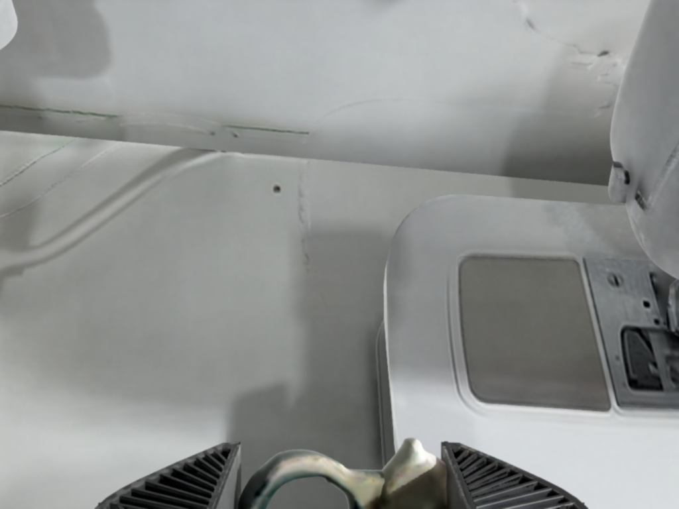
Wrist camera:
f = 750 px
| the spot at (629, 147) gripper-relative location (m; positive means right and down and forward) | (+0.103, -0.089, +0.083) |
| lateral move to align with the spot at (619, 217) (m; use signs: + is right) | +0.142 |
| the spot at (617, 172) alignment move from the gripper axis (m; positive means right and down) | (+0.099, -0.080) |
